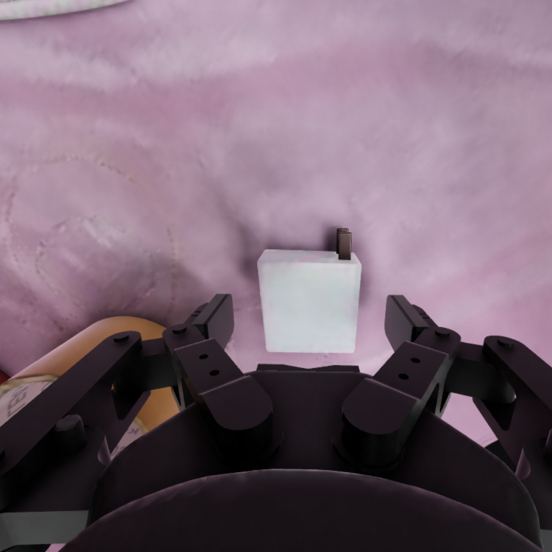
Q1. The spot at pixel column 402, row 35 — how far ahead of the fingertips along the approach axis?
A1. 1.9 centimeters

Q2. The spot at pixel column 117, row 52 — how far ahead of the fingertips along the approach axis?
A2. 1.9 centimeters

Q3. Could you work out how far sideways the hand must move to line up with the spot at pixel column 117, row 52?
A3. 9.3 centimeters left

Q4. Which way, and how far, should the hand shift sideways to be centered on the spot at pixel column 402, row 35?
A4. 4.1 centimeters right

